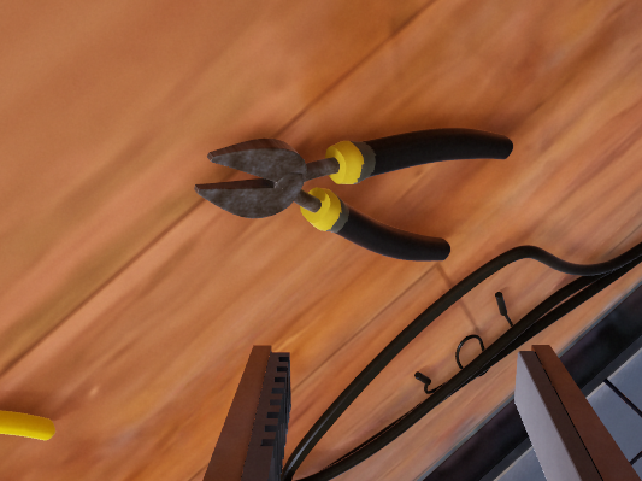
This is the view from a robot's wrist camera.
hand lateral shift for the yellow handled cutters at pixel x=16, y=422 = left: 7.2 inches
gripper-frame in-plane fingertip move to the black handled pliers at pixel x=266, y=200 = left: 2.1 inches, down: 1.0 inches
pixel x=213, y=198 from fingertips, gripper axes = left: 3.0 inches, down: 0.8 inches, forward: 8.5 inches
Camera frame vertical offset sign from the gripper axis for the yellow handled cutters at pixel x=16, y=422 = down
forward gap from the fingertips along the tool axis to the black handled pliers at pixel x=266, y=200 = 9.2 inches
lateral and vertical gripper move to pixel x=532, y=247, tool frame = right: 5.2 inches, down: 4.3 inches
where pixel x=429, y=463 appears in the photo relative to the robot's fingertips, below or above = below
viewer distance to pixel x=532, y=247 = 22.5 inches
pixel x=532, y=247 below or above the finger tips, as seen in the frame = above
